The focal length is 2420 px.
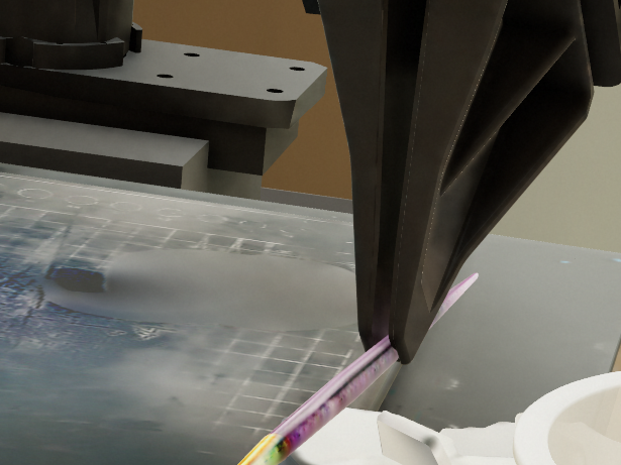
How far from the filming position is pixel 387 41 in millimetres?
492

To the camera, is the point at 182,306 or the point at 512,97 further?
the point at 182,306

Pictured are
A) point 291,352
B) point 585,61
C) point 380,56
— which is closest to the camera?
point 380,56

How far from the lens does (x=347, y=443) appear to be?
0.557 metres

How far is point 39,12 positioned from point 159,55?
0.184ft

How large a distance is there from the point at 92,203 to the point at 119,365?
0.147 metres

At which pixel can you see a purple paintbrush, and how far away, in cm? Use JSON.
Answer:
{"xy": [284, 433], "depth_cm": 44.7}

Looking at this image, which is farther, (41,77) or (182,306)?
(41,77)

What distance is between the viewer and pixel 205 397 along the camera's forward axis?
1.966 feet

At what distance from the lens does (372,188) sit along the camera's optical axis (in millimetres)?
495

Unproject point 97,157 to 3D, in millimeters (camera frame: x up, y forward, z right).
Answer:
(25, 823, -72)

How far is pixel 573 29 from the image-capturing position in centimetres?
51.8

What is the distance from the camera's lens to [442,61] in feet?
1.599

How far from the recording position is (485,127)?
507mm

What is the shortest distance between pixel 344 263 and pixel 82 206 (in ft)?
0.293

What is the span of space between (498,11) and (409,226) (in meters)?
0.047

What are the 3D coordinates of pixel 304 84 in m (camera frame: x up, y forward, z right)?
(0.053, 0.871, -0.002)

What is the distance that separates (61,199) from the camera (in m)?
0.757
